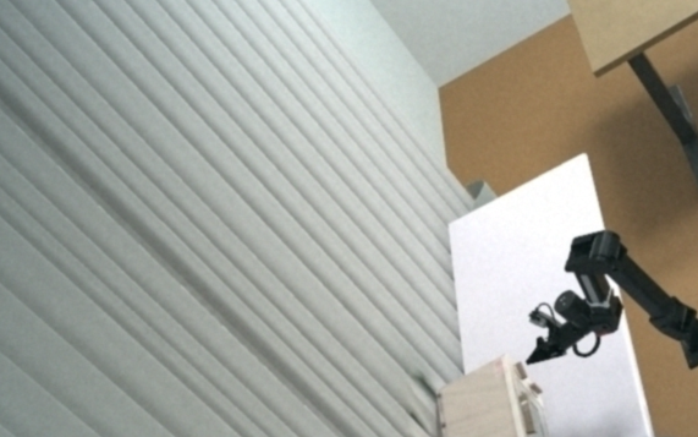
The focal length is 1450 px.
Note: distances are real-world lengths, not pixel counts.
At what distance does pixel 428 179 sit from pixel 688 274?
962mm

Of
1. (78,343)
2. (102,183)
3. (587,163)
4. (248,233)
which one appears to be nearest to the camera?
(78,343)

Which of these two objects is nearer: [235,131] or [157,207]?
[157,207]

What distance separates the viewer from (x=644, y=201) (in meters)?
5.199

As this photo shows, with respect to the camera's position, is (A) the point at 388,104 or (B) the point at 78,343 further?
(A) the point at 388,104

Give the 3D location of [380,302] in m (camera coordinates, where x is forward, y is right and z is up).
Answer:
(3.730, 0.082, -0.217)

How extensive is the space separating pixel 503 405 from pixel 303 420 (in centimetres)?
67.6

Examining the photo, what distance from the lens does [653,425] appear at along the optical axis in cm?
448.2

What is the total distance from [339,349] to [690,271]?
6.144 feet

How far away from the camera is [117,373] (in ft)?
8.267

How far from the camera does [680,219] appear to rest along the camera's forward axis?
502.6 centimetres

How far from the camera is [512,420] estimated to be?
3.473m

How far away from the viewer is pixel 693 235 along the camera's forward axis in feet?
16.187

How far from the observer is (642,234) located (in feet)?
16.701

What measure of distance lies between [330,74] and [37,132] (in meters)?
1.640

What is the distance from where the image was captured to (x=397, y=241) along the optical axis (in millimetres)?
4079

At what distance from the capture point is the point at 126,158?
2909 millimetres

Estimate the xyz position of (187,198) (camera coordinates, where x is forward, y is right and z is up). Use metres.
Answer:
(3.059, -0.339, 0.041)

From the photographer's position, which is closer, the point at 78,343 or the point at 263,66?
the point at 78,343

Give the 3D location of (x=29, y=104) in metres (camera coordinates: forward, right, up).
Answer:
(2.683, -0.587, 0.209)

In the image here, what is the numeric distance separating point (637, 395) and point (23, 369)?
177.6 cm

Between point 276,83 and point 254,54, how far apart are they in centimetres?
9.9

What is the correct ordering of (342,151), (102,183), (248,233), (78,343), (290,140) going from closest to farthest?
(78,343) < (102,183) < (248,233) < (290,140) < (342,151)
